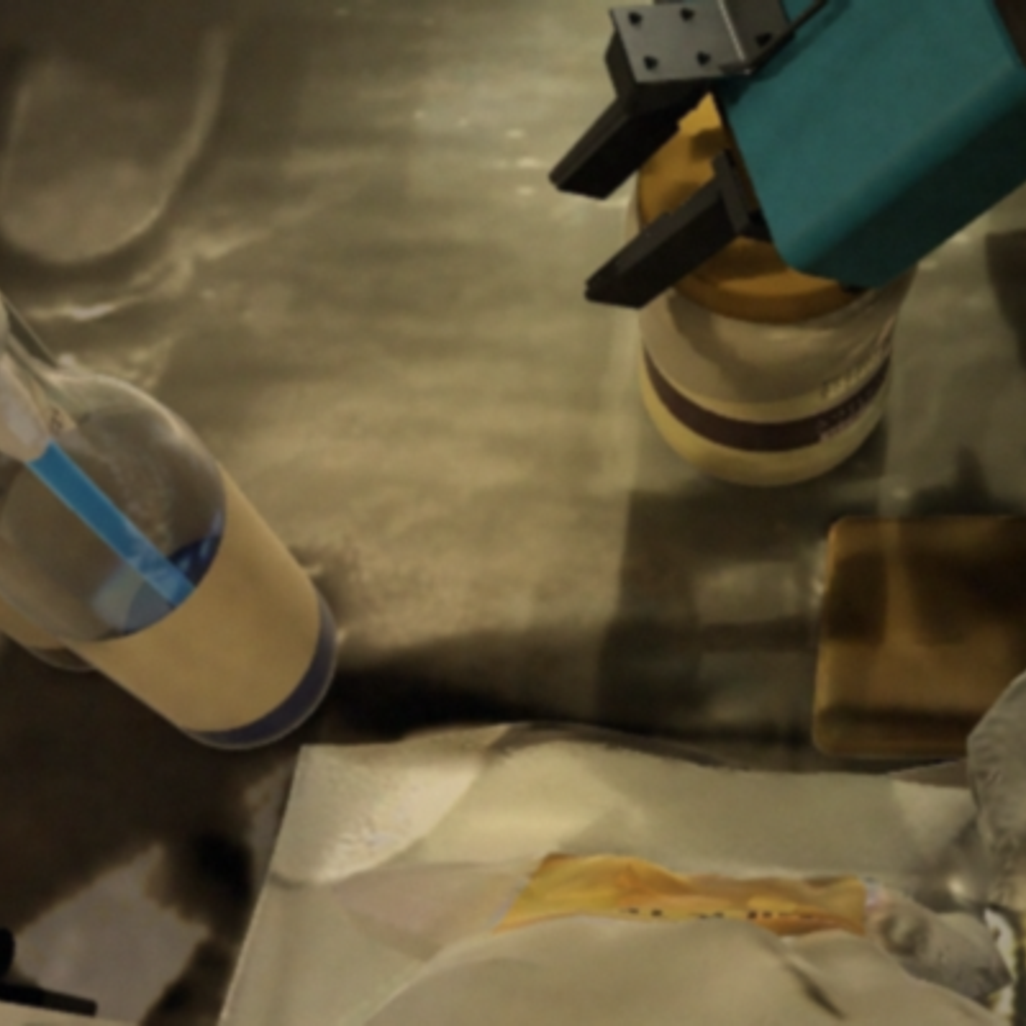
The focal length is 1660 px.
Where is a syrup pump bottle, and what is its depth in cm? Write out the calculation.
Location: (157, 542)
Edge pixels: (16, 610), (212, 455)
Span in pixels = √((212 − 16)² + (610 − 455)²) = 250 px
Physical span ≈ 7.5 cm
Distance = focal length × physical span ÷ span in pixels = 1660 × 7.5 ÷ 250 = 49.8 cm
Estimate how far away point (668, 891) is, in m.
0.46
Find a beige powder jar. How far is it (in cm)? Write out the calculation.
Location: (727, 378)
Edge pixels: (643, 394), (894, 369)
Span in pixels = √((894 − 643)² + (394 − 369)²) = 252 px
Physical span ≈ 9.7 cm
Distance = focal length × physical span ÷ span in pixels = 1660 × 9.7 ÷ 252 = 63.9 cm
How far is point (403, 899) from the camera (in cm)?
48.7
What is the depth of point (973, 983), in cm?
43.6
